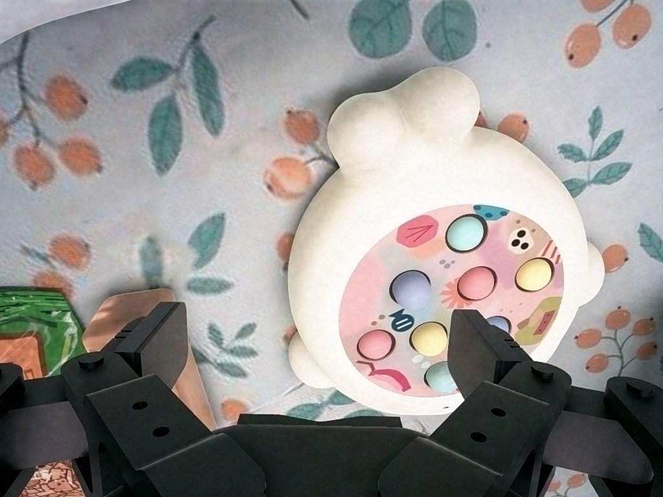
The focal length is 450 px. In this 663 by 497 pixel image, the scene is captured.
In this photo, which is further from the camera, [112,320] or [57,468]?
[57,468]

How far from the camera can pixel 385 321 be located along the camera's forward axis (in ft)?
0.900

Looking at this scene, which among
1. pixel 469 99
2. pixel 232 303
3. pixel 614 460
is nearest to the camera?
pixel 614 460

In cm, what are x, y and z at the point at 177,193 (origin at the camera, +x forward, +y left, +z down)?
(27.2, 9.2, -3.3)

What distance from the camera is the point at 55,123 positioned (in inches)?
9.68

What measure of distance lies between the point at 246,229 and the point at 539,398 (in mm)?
222

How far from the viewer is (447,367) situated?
293 mm

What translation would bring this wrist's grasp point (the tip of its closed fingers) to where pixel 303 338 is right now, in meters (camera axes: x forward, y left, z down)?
(0.139, 0.014, 0.032)

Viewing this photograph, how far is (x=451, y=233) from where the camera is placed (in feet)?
0.820

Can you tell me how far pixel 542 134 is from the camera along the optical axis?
0.283m

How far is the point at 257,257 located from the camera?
11.75 inches

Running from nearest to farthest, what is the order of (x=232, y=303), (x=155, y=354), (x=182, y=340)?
(x=155, y=354)
(x=182, y=340)
(x=232, y=303)

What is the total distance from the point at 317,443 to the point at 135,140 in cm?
22.7

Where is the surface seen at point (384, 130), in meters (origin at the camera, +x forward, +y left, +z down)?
(0.212, -0.025, -0.055)

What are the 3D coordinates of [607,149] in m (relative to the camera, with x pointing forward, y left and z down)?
(0.292, -0.177, -0.064)

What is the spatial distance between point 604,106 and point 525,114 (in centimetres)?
5.0

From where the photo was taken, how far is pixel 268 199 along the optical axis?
0.921 ft

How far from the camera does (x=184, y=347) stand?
0.145 m

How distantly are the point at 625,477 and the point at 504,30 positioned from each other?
9.14 inches

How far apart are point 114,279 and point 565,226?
0.911ft

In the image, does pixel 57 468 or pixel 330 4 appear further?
pixel 57 468

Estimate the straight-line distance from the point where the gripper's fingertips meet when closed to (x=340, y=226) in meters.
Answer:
0.103

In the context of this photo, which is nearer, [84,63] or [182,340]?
[182,340]

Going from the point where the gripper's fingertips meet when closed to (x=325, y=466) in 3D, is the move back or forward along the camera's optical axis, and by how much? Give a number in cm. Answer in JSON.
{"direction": "back", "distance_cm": 8.0}

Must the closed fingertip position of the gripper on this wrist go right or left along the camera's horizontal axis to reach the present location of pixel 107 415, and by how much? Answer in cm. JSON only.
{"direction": "left", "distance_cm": 3.3}

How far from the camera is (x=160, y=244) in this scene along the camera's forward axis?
286mm

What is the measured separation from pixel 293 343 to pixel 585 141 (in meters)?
0.235
